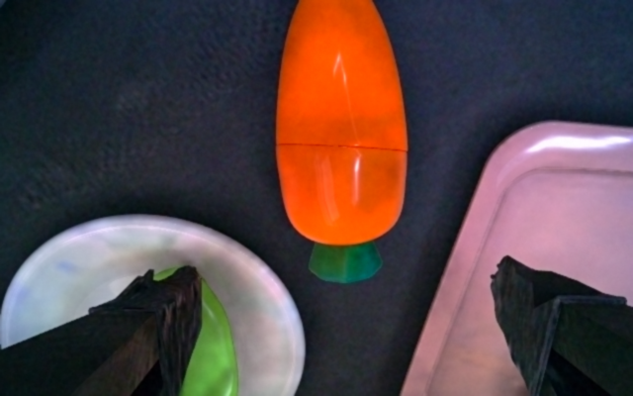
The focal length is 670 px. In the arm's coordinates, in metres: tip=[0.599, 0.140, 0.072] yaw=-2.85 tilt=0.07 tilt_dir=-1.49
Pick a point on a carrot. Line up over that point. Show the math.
Carrot: at (358, 110)
Where the gripper would land: (340, 213)
Gap right in the image ~ 0.004 m
Gap up in the image ~ 0.027 m
Image right, in the arm's axes = (cos(yaw), sin(yaw)) = (cos(-2.85), sin(-2.85)) = (-0.958, -0.287)
Image up, in the arm's axes = (-sin(yaw), cos(yaw)) = (0.287, -0.958)
Move = gap right * image right + gap up * image up = 0.004 * (-0.958, -0.287) + 0.027 * (0.287, -0.958) = (0.004, -0.027) m
New position = tip + move = (0.599, 0.140) + (0.004, -0.027) = (0.603, 0.113) m
Distance to move = sqrt(0.004**2 + (-0.027)**2) = 0.027 m
Lined up before the move (within 0.02 m)? 0.027 >= 0.02, so no
